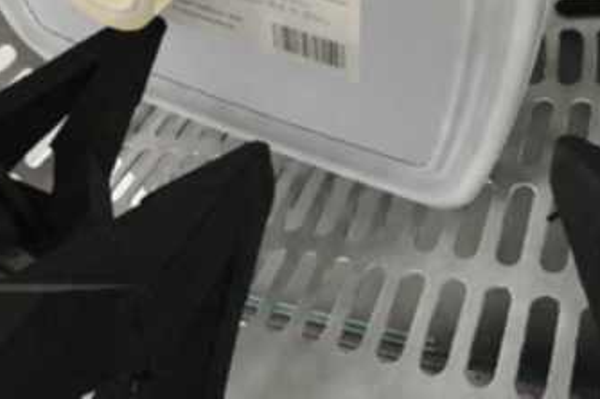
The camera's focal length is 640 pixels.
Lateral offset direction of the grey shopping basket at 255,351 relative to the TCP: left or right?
left
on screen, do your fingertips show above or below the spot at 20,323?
above
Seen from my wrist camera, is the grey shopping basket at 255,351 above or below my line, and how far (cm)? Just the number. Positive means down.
10.7
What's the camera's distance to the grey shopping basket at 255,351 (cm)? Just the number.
22.9
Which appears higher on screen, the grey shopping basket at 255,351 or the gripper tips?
the gripper tips
